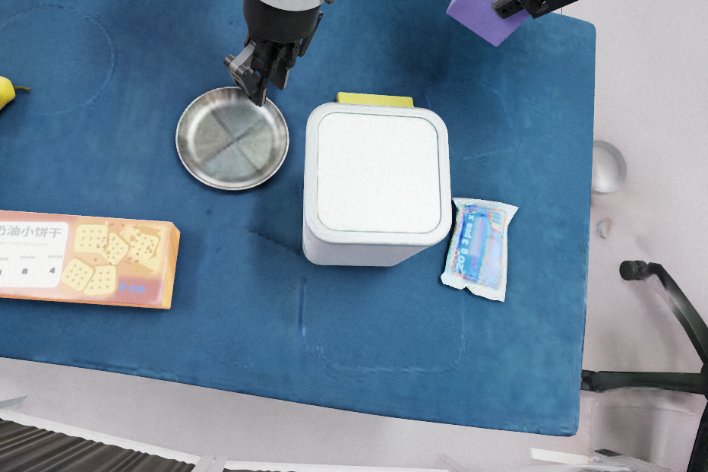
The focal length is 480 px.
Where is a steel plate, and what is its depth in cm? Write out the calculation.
Position in the image: (211, 131)
Edge pixels: (179, 119), (284, 159)
Size in the image = sqrt((284 - 179)**2 + (159 - 119)**2) = 112 px
True size ~ 14.1 cm
Depth = focal length * true size / size in the image = 480 * 14.1 / 112 = 60.4 cm
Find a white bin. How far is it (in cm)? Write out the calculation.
Position in the image: (381, 199)
Edge pixels: (303, 183), (450, 186)
Size in the image = sqrt((450 - 303)**2 + (186 - 183)**2) = 147 px
True size ~ 14.0 cm
Depth = focal length * true size / size in the image = 480 * 14.0 / 147 = 45.7 cm
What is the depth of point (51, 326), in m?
0.543
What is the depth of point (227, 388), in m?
0.553
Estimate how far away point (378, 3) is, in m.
0.690
